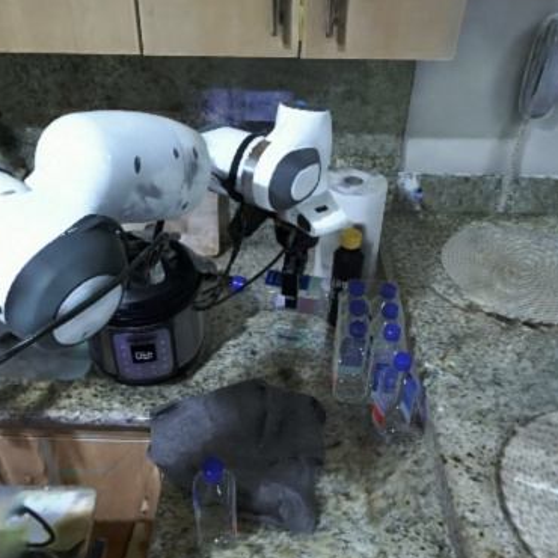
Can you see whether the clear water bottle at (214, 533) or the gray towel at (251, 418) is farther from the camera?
The gray towel is the more distant one.
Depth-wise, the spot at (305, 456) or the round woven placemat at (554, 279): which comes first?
The spot at (305, 456) is closest.
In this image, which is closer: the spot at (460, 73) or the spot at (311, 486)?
Going with the spot at (311, 486).
